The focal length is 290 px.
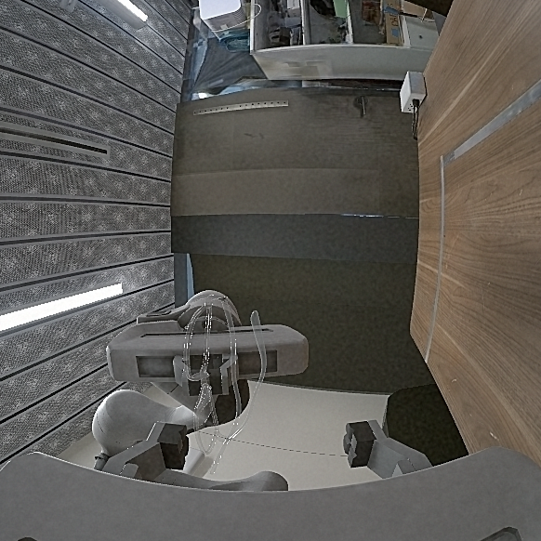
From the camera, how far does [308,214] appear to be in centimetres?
198.0

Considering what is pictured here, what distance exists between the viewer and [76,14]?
909mm

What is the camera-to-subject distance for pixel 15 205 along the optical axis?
3.019 feet

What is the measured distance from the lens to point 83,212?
1.339 meters

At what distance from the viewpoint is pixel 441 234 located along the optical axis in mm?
578

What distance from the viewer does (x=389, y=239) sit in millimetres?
1820

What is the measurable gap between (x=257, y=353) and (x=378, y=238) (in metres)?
1.749

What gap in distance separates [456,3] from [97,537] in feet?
2.255

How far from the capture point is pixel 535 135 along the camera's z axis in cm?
20.1

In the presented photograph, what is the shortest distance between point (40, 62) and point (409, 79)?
1.569 m

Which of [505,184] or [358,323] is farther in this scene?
[358,323]

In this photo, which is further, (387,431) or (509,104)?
(387,431)

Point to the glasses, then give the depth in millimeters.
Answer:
(200, 344), 210 millimeters

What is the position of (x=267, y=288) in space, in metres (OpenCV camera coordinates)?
(-0.023, 0.131, 2.121)

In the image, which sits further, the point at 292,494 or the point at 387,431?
the point at 387,431

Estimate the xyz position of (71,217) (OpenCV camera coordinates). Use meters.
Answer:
(-1.034, -0.269, 1.261)

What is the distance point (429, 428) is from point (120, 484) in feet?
5.771

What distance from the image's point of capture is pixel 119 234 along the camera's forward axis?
165.2cm
